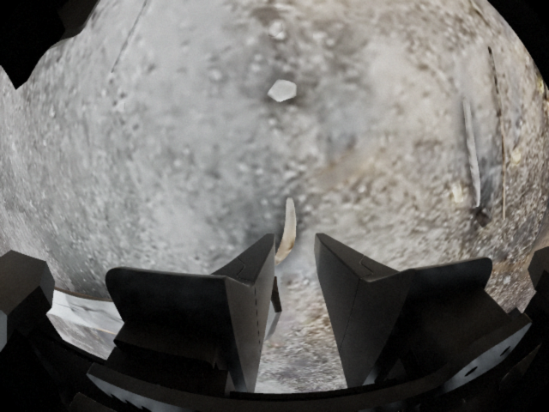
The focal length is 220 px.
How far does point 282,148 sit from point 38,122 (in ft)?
0.72

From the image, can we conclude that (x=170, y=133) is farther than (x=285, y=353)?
No

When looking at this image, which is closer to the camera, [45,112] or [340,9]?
[340,9]

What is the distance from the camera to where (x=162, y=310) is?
0.127 ft

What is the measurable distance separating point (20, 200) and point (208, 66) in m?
0.28

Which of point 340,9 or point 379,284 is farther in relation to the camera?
point 340,9

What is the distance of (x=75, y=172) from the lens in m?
0.13

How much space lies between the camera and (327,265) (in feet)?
0.28

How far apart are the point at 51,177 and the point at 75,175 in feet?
0.14

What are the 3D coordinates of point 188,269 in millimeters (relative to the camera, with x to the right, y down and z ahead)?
(-66, 48, 158)

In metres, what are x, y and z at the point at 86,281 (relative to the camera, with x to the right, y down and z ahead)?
(-0.216, 0.086, 0.183)

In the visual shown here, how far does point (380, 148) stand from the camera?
11.5cm

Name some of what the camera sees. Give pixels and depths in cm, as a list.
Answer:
- small dark chip (482, 218): 12.0 cm
- short cream twig (286, 239): 13.4 cm
- pale flat pebble (287, 91): 10.1 cm
- bent grey twig (473, 166): 10.7 cm

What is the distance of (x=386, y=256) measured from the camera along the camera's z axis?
14.6 cm

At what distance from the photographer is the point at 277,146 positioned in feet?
0.39

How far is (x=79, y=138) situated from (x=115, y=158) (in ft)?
0.14

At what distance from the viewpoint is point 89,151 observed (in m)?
0.12

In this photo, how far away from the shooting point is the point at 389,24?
8.3 cm
